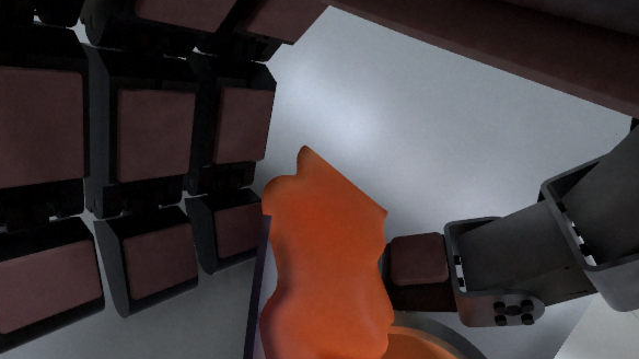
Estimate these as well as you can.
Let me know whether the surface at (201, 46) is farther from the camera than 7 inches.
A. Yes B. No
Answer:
B. No
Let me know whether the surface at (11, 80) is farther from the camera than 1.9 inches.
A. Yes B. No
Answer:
A. Yes
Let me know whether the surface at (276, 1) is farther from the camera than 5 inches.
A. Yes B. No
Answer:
B. No
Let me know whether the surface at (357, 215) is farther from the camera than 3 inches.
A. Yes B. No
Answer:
A. Yes
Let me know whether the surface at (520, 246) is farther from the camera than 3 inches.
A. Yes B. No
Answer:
A. Yes
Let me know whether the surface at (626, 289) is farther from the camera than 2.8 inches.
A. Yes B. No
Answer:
A. Yes
